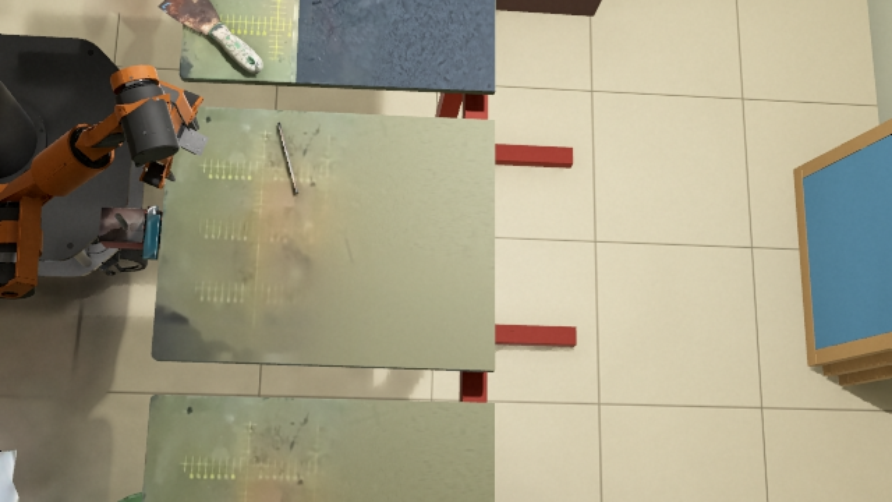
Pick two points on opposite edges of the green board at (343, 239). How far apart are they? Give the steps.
Actual size ~ 51.0 cm
Edges: (160, 233), (494, 244)
Size in the image = sqrt((494 - 160)**2 + (244 - 233)**2) = 334 px
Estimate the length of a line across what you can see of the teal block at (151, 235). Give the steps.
Actual size ~ 8.5 cm
Edges: (149, 259), (155, 205)
Size in the image = sqrt((155 - 149)**2 + (259 - 205)**2) = 54 px
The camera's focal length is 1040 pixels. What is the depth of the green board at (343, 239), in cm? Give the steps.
Distance from the camera = focal length * actual size / size in the image = 1040 * 51.0 / 334 = 158.8 cm
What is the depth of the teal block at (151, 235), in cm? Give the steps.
Distance from the camera = focal length * actual size / size in the image = 1040 * 8.5 / 54 = 163.7 cm
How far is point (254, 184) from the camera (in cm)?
160.5
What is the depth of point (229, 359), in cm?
153.5
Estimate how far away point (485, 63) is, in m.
1.693
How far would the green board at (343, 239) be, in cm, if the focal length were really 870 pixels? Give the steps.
Distance from the camera = focal length * actual size / size in the image = 870 * 51.0 / 334 = 132.8 cm
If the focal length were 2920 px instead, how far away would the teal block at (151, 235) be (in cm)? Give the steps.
Distance from the camera = focal length * actual size / size in the image = 2920 * 8.5 / 54 = 459.6 cm
